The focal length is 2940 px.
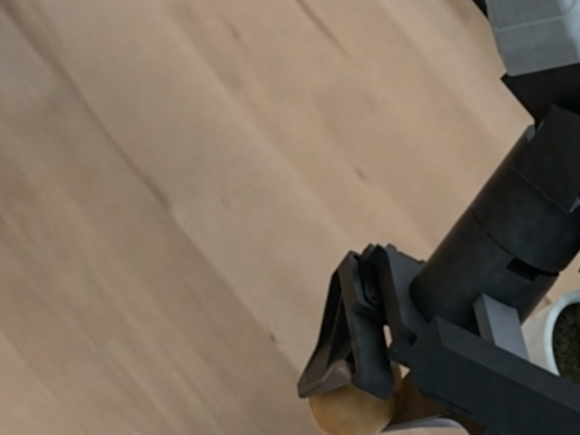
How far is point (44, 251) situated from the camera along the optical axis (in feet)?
5.260

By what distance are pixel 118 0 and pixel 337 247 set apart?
19.2cm

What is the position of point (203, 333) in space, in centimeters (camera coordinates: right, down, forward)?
(-4.8, 6.4, 163.3)

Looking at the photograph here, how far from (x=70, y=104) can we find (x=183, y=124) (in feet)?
0.236

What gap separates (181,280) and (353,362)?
0.212 m

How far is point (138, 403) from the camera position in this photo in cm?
158.9

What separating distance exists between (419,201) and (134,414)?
0.264 meters

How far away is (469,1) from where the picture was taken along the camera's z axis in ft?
6.094

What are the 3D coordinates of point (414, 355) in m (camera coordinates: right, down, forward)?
(0.058, 0.065, 1.373)

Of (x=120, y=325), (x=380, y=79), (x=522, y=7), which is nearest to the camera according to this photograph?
(x=522, y=7)

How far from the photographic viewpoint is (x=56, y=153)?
163.8 centimetres

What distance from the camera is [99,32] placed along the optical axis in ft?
5.555

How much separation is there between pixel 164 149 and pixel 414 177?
0.562 ft

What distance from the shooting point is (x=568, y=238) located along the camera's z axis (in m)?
1.410

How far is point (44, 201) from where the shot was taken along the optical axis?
5.311ft

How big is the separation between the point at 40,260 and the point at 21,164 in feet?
0.192

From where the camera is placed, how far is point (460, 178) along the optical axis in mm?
1784

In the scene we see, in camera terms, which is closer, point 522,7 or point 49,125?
point 522,7

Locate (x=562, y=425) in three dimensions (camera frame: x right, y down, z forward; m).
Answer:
(0.128, 0.098, 1.381)

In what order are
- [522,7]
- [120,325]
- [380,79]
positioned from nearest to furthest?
1. [522,7]
2. [120,325]
3. [380,79]

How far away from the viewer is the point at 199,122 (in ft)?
5.578

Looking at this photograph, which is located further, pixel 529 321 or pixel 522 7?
pixel 529 321
